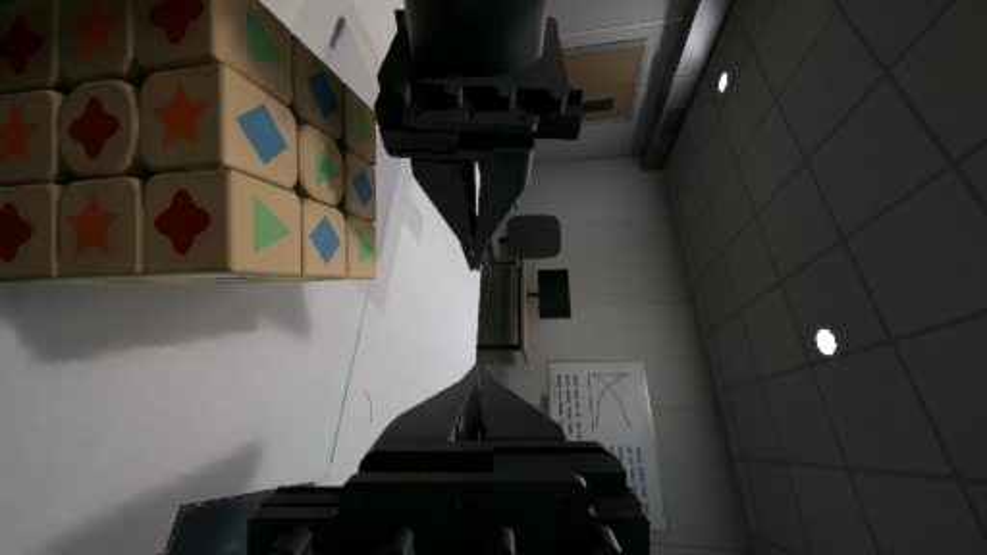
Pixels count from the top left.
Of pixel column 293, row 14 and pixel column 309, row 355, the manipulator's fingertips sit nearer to pixel column 309, row 355.
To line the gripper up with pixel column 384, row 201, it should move 5 inches to the left and 5 inches up.
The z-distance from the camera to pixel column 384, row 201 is 15 inches.
